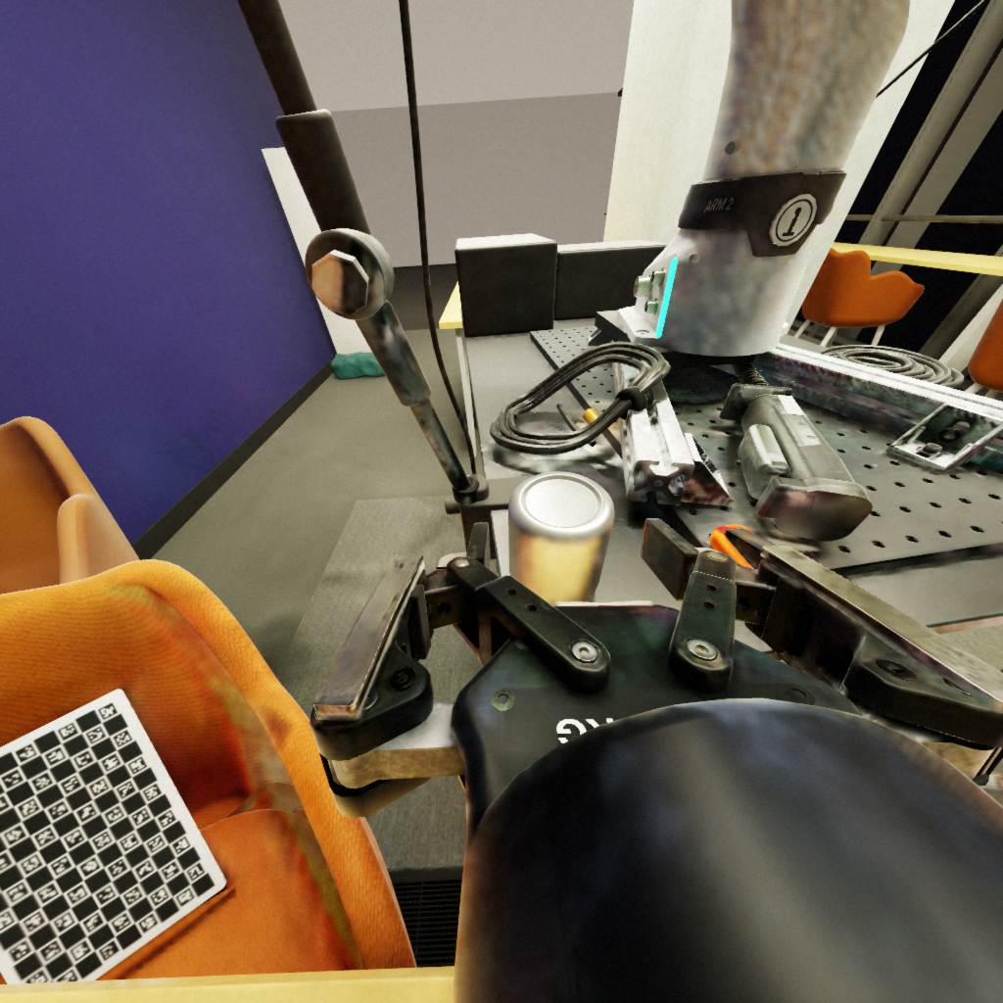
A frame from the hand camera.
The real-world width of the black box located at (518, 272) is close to 19 centimetres.
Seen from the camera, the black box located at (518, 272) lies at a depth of 61 centimetres.
